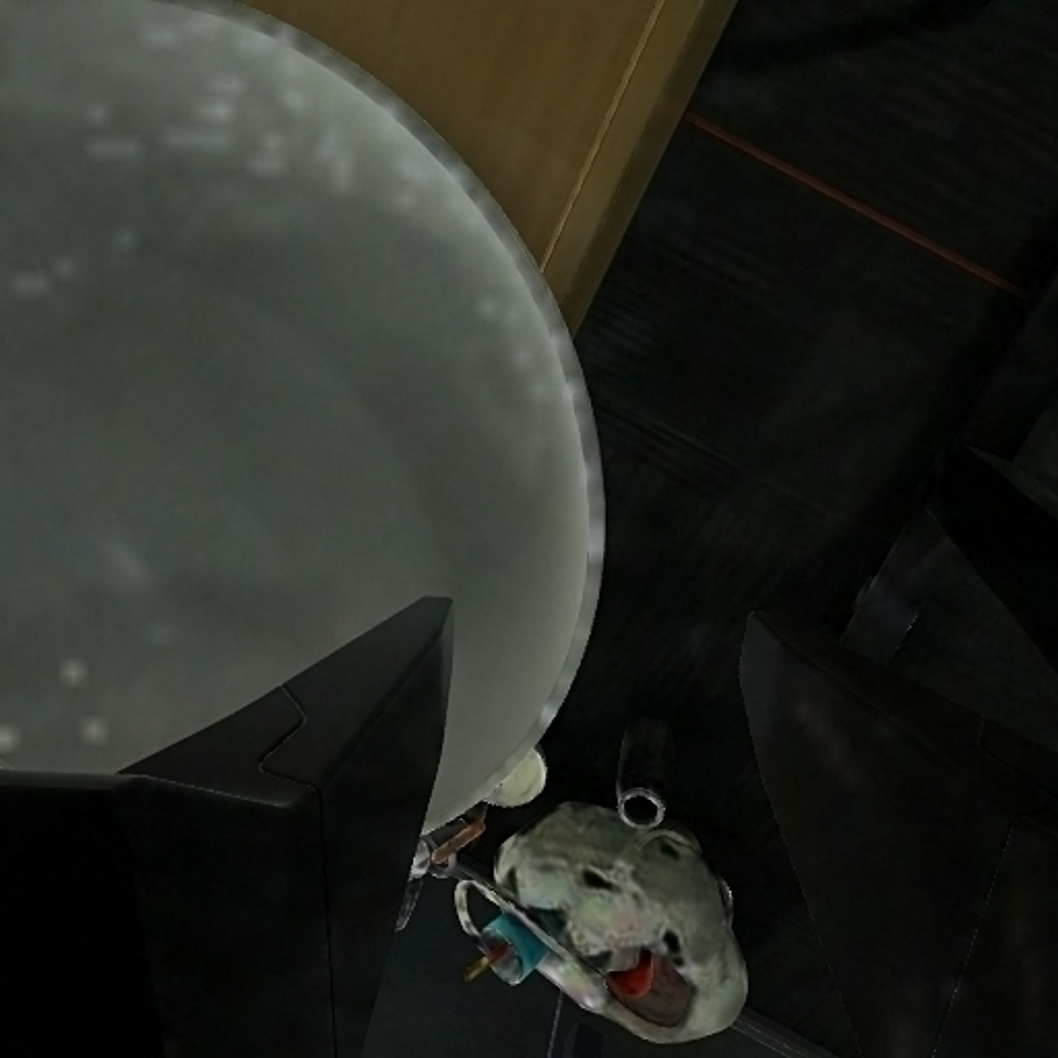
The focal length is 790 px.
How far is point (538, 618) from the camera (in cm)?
17.3
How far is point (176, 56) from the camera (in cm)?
13.9
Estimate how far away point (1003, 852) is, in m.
0.057
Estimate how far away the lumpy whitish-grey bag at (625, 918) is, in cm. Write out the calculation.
Real span: about 37.9 cm
Endpoints: (494, 875), (743, 957)
Span in pixels = sqrt((743 - 494)^2 + (957 - 875)^2) = 262 px
Depth = focal length * real span / span in pixels = 790 * 37.9 / 262 = 114.3 cm
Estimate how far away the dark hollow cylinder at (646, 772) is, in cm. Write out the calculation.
Real span: about 7.1 cm
Endpoints: (618, 769), (671, 775)
Span in pixels = sqrt((671 - 618)^2 + (775 - 769)^2) = 53 px
Depth = focal length * real span / span in pixels = 790 * 7.1 / 53 = 105.8 cm
